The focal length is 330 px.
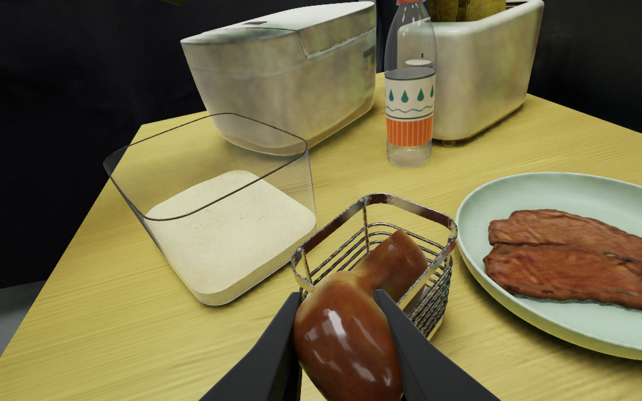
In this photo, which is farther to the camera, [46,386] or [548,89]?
[548,89]

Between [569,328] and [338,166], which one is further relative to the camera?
[338,166]

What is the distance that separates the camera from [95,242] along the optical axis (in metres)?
0.427

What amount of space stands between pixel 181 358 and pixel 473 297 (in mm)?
253

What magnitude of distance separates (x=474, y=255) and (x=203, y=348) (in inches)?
10.10

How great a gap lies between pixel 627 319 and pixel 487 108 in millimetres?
337

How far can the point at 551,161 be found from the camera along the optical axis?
0.432m

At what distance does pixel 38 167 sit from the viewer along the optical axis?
3.398 feet

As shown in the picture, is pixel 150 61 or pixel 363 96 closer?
pixel 363 96

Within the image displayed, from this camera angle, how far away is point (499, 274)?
276 mm

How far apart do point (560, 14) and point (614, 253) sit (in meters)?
0.524

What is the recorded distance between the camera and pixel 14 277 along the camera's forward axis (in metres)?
1.203

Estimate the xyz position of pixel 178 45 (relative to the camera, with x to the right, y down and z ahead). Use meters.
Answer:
(-0.436, -0.474, 1.000)

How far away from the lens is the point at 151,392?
25.4cm

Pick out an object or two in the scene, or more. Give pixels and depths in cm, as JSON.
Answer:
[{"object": "clear plastic box", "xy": [252, 220], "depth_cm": 28.1}, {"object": "clear plastic water bottle", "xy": [404, 34], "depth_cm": 37.1}, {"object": "white rice cooker", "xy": [306, 70], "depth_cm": 46.4}, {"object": "metal wire basket", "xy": [428, 321], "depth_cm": 22.3}, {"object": "brown meat slice", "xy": [567, 275], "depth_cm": 26.7}]

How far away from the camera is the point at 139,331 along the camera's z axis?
302 millimetres

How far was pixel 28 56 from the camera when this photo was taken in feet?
2.945

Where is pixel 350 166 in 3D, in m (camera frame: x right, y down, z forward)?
(0.044, -0.052, 0.496)
